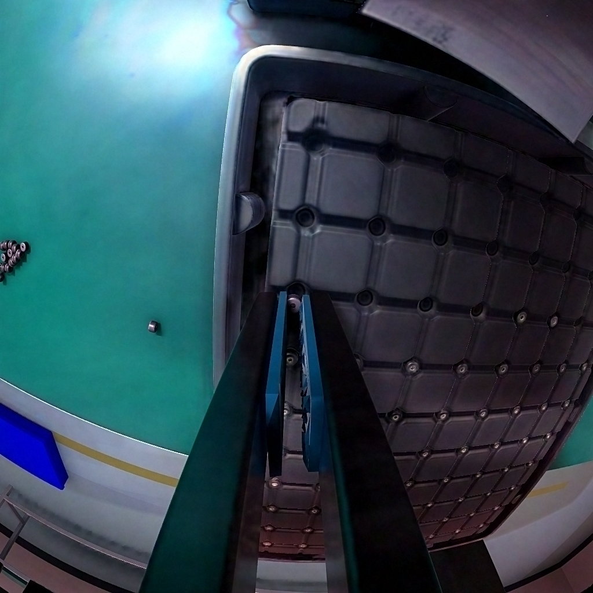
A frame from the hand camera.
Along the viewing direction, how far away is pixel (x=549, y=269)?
approx. 98 mm
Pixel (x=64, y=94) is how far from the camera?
approx. 102 mm
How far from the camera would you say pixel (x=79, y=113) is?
approx. 107 mm
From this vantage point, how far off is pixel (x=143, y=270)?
approx. 133 mm
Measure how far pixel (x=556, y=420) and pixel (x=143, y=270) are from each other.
approx. 244 mm
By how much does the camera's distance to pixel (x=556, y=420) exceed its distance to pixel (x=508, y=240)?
approx. 32 mm
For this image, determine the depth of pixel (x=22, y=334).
approx. 145 mm
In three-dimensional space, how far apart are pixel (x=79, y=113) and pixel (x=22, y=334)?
approx. 142 mm
